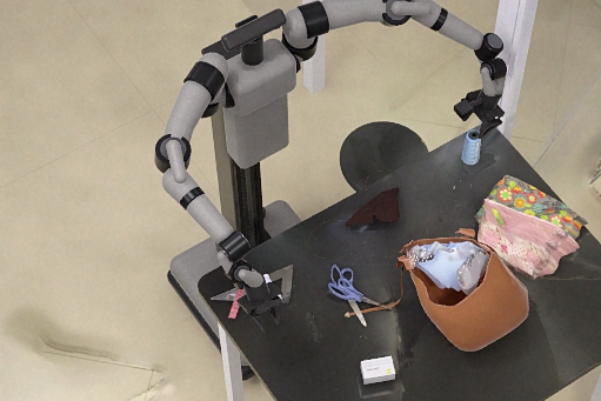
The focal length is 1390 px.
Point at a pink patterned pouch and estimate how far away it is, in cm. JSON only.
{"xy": [526, 248], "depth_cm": 376.7}
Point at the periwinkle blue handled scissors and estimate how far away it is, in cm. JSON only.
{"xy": [352, 294], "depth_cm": 372.9}
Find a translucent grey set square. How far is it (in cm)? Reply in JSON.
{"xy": [284, 273], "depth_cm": 377.8}
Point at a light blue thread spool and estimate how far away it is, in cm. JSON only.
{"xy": [471, 140], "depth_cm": 389.4}
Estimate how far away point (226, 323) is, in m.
3.695
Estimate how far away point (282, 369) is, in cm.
363.1
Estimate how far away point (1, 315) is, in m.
4.732
